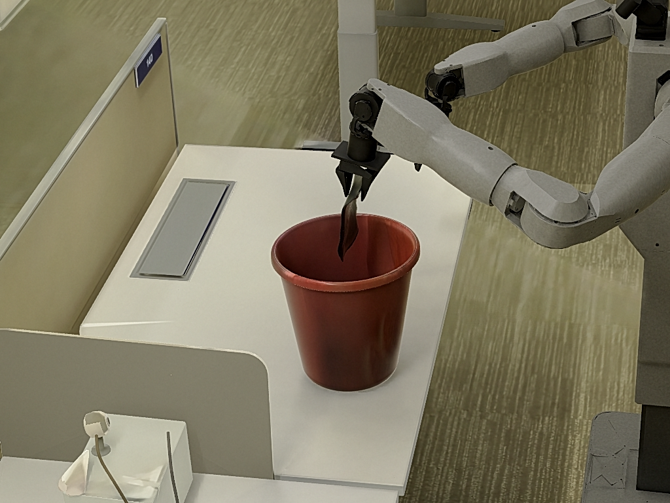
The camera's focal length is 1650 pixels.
What's the z-distance of the red wastebasket at (x=373, y=285) from the camera?
A: 5.04 meters B: 2.11 meters C: 3.26 meters D: 1.36 meters
-> C: 3.26 meters
i need the depth for the spot at (x=423, y=130)
A: 3.10 meters B: 5.83 meters
-> A: 3.10 meters
is the grey cable flap lid at (x=168, y=253) further away than 2.1 meters from cam
A: No B: Yes
-> B: Yes
